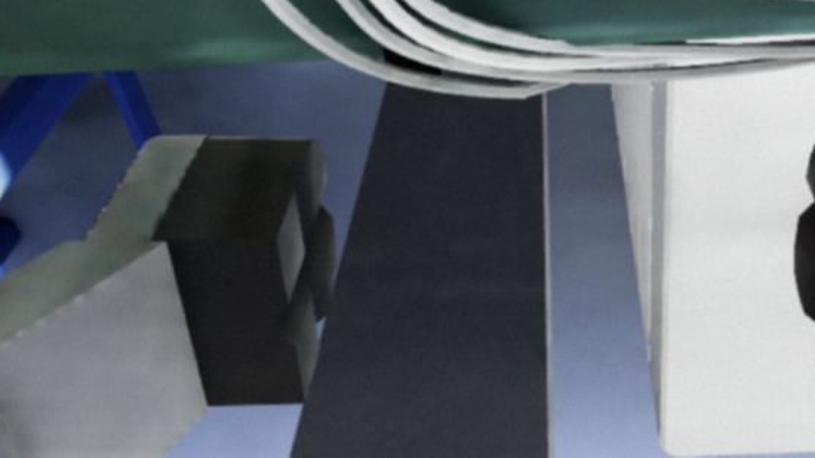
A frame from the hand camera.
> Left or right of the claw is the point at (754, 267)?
Easy: right.
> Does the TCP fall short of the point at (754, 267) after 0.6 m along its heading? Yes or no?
No.
